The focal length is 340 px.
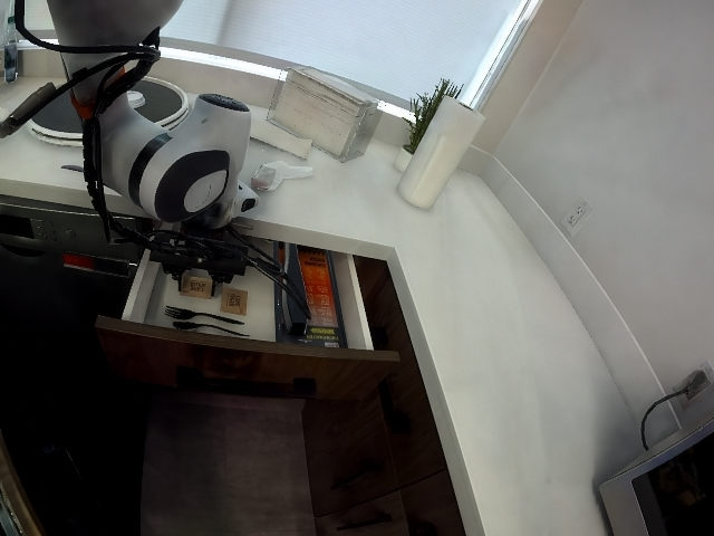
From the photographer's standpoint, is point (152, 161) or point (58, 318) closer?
point (152, 161)

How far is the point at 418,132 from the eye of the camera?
91.7 centimetres

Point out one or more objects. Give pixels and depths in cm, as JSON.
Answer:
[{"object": "black plastic fork", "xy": [186, 313], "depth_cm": 56.0}, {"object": "open drawer", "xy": [175, 356], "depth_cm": 43.6}, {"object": "green plant", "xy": [431, 109], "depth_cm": 86.7}, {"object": "white paper towel roll", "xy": [460, 126], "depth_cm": 70.5}, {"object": "pale rectangular block", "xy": [349, 88], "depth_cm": 84.3}]

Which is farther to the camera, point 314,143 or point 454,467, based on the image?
point 314,143

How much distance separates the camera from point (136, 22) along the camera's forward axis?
0.15m

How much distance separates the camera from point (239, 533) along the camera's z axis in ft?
2.71

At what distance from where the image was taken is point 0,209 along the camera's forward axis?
0.40 metres

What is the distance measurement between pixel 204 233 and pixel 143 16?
322 millimetres

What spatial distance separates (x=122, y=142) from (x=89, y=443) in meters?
1.08

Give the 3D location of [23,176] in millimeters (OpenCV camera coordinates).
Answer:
(-620, -169, 408)

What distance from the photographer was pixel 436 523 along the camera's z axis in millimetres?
412

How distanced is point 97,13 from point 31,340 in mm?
1055

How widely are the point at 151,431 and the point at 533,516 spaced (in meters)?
1.15

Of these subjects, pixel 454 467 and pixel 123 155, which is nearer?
pixel 123 155

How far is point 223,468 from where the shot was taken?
96.8 cm

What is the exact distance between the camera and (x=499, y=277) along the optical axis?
77.1cm

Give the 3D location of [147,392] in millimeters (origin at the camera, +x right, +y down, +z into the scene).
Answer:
(-756, 450, 1027)

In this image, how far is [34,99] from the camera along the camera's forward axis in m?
0.13
